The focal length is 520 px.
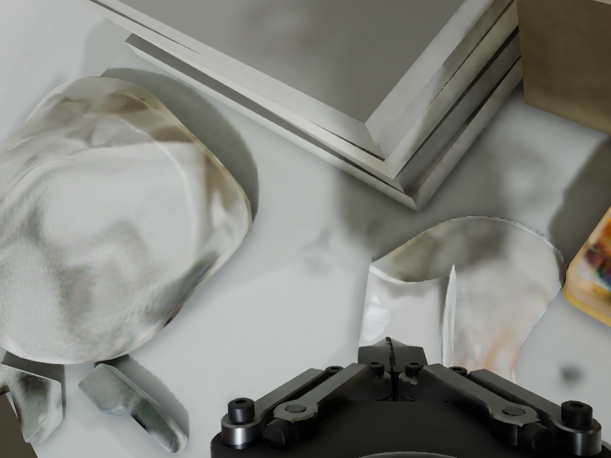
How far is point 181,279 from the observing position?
1.048ft

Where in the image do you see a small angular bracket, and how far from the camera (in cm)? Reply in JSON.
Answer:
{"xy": [38, 424], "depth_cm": 33.1}

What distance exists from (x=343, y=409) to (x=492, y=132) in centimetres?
21.8

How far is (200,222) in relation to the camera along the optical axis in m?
0.315

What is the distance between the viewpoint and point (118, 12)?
0.388 metres

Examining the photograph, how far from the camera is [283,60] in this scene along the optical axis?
0.268 metres

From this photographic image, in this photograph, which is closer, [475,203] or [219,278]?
[475,203]

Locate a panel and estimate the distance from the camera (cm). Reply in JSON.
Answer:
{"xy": [445, 102], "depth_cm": 27.3}

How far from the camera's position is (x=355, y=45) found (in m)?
0.252

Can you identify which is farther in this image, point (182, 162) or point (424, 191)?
point (182, 162)

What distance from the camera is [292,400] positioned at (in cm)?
13.9

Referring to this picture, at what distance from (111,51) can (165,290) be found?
429mm

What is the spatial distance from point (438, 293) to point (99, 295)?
199 mm

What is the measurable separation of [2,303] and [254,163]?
0.190 m

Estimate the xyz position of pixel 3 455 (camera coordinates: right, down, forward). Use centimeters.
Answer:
(-37.1, 27.9, 65.3)

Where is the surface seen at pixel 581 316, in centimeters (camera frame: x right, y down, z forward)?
(13.0, 4.1, 24.4)

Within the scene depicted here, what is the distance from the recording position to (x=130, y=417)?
0.322 meters

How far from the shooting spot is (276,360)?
0.980 ft

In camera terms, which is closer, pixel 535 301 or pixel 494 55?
pixel 535 301
